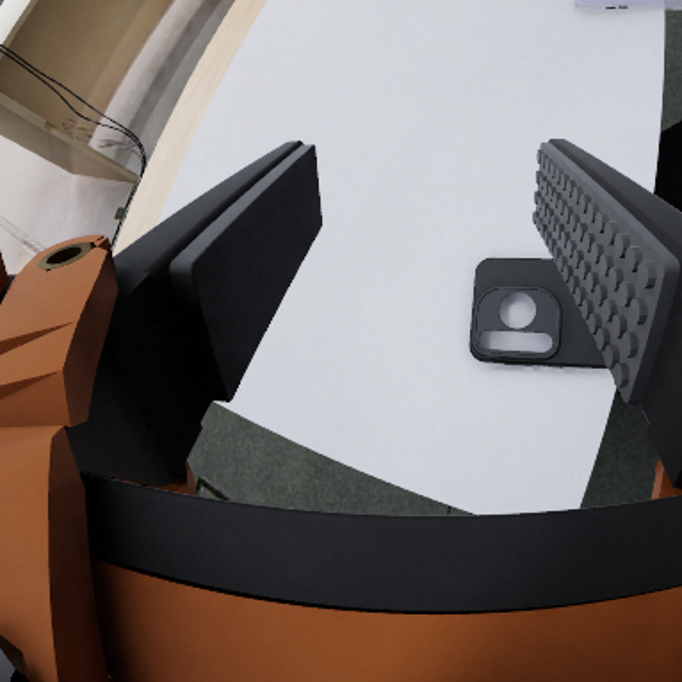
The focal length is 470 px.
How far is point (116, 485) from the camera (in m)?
0.021
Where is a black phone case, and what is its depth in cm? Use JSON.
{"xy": [506, 278], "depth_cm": 33.9}
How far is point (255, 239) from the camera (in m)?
0.067
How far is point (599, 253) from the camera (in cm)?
6.4
